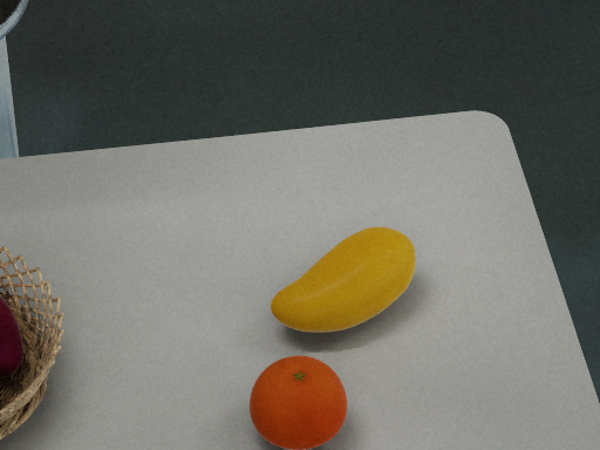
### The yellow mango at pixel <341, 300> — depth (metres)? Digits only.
1.74

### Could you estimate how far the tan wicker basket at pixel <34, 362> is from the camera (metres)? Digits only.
1.72

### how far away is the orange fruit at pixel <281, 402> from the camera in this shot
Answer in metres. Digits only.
1.65

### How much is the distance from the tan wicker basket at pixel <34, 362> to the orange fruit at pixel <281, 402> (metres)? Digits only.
0.21

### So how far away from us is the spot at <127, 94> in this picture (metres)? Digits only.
3.13

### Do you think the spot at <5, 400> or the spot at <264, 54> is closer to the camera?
spot at <5, 400>

